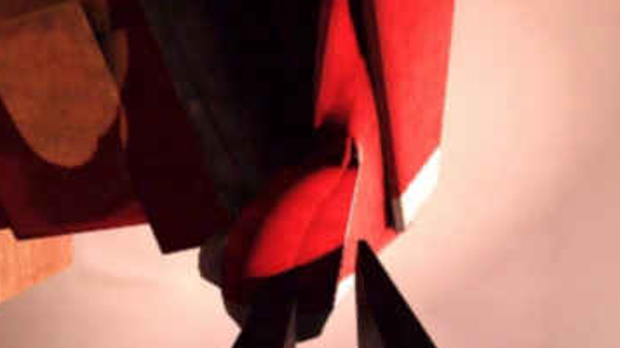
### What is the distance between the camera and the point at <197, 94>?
122 mm

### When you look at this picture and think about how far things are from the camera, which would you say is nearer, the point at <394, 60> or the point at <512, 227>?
the point at <394, 60>

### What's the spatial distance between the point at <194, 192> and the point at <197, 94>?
78 mm

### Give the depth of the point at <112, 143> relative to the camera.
202 mm

